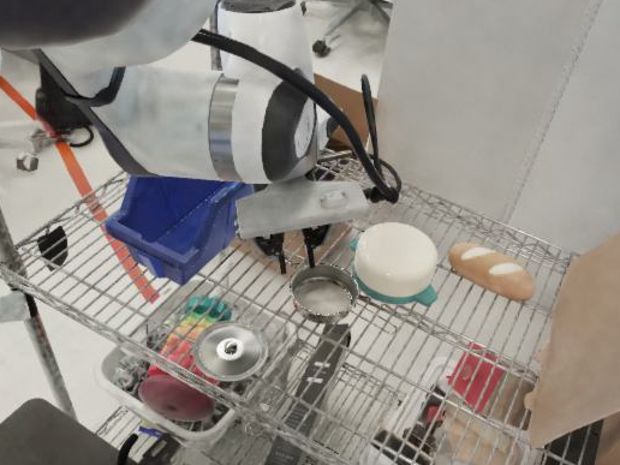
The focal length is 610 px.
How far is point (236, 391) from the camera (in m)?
1.277
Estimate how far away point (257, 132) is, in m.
0.504
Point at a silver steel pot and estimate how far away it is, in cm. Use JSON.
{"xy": [332, 302], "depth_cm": 89.2}
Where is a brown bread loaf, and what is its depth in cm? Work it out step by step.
Pixel: (483, 262)
Opposite edges: (449, 252), (534, 289)
Size in the image = sqrt((534 - 449)^2 + (289 - 252)^2) = 93 px
True size: about 13.7 cm
Distance from the camera = focal length * true size / size in the image = 610 * 13.7 / 93 = 89.9 cm
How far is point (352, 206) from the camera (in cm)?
63.0
